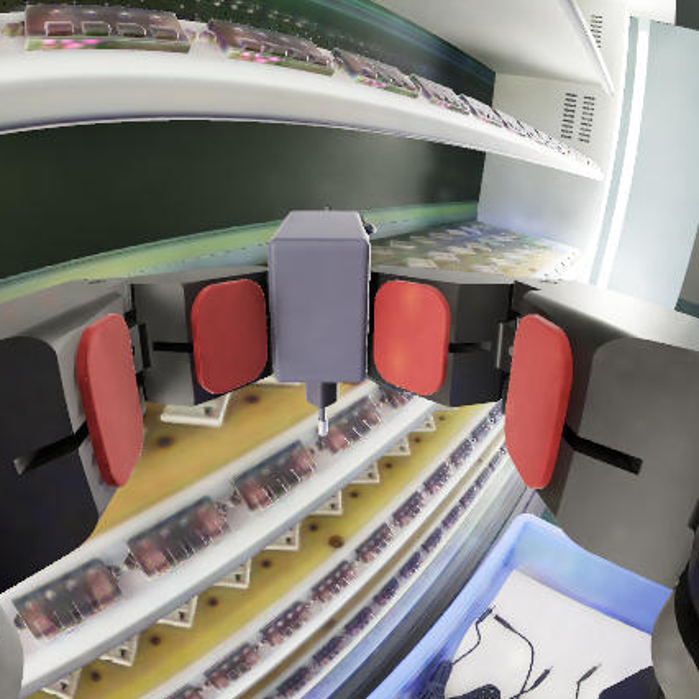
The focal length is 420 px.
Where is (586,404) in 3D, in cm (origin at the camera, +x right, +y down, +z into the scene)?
(3.9, 1.0, 6.1)

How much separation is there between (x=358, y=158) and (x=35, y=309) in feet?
2.246

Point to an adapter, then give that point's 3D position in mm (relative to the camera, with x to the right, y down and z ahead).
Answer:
(333,310), at (-5, -13, 135)

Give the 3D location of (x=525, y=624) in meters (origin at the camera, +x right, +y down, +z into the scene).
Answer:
(0.236, 0.386, 0.455)

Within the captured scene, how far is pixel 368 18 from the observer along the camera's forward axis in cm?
53.9

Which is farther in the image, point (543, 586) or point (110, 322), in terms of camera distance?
point (543, 586)

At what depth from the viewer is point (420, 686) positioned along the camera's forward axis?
0.386 meters

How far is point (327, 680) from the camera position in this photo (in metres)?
0.545

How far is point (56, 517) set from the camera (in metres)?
0.057

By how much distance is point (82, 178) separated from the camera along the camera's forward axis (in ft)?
1.154

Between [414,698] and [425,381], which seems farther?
[414,698]

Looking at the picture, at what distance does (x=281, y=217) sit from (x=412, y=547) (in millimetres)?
610

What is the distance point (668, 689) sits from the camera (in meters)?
0.030

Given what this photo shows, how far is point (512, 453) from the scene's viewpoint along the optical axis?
88 millimetres

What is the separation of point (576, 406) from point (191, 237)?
51.0cm

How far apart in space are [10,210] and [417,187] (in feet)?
2.479

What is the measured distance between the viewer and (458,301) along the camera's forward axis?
0.373ft
